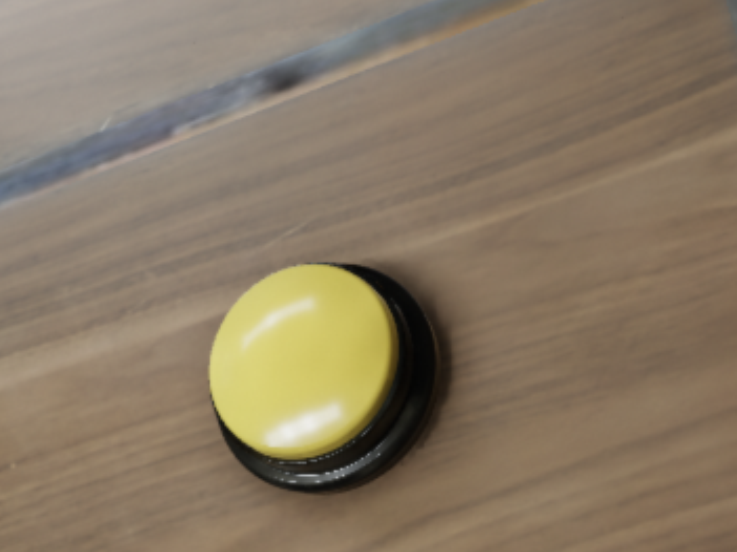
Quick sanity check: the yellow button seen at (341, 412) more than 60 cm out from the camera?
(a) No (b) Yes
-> b
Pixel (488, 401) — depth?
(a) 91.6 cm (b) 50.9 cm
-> a
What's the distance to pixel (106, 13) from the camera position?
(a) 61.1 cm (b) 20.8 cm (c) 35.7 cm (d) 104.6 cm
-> d
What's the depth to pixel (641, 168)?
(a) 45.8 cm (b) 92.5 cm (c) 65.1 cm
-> b
